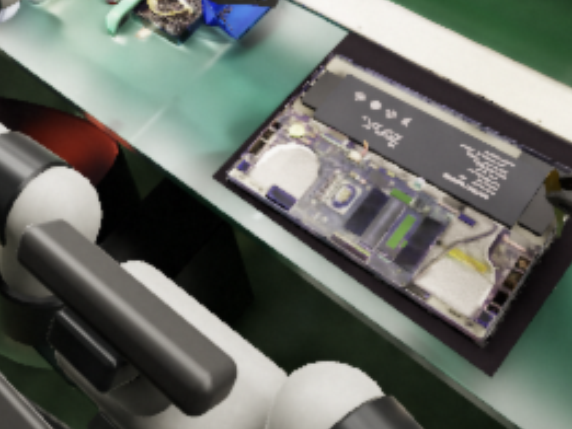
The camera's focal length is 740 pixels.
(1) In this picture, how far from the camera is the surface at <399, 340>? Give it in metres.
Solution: ~0.867 m
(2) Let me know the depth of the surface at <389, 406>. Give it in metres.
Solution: ~0.495 m
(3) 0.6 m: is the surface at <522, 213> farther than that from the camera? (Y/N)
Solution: Y
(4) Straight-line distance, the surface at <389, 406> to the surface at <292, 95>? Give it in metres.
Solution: ~0.605 m
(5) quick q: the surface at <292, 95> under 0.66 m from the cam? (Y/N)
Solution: N
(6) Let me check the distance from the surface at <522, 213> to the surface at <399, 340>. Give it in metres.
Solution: ~0.206 m
